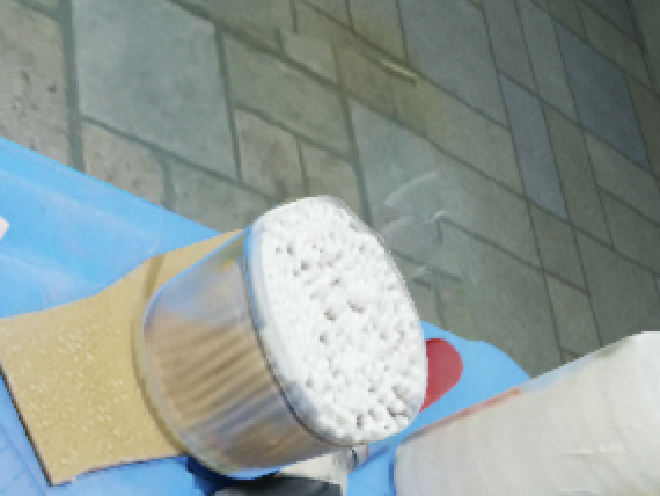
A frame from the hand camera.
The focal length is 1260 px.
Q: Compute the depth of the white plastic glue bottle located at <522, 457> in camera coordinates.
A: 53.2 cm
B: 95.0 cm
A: A
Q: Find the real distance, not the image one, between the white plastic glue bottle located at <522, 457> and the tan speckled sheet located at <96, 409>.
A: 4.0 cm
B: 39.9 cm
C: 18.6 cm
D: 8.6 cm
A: C
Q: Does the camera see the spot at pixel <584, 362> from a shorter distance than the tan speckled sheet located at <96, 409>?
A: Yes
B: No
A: B
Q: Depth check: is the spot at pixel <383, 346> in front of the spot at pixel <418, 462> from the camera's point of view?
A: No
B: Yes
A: B
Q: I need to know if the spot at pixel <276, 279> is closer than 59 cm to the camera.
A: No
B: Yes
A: B
